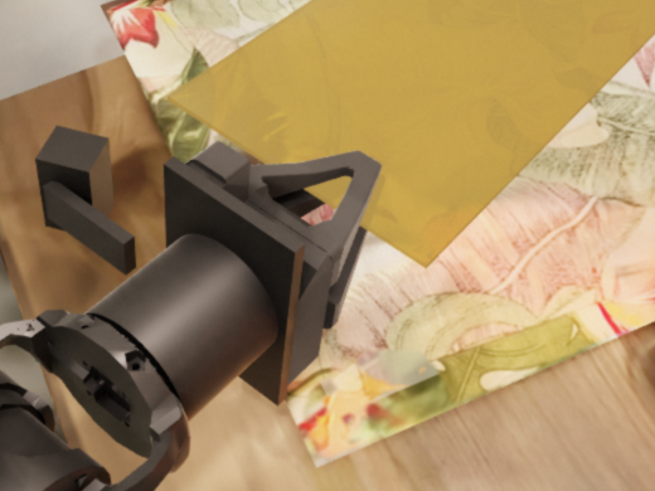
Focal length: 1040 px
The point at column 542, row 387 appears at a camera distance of 497 millimeters.
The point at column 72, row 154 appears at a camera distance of 436 millimeters.
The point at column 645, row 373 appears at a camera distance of 500 millimeters.
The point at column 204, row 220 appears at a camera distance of 399 millimeters.
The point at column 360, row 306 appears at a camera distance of 520 millimeters.
